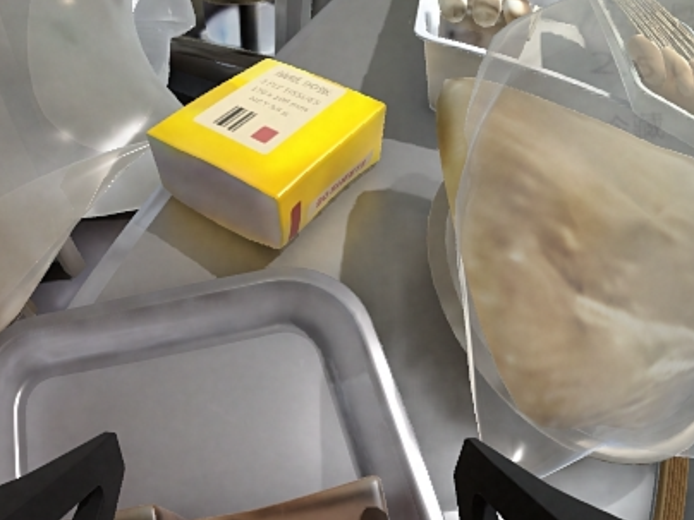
Query: left/right distance from the fingertips to the yellow tissue pack at [231, 160]
Result: Estimate: 33 millimetres left.
Query: Determine the axial distance between the fingertips and the spot at pixel [229, 251].
Result: That'd be 146 millimetres.
Query: Determine the axial distance between the fingertips and the yellow tissue pack at [231, 160].
Result: Estimated 135 millimetres.
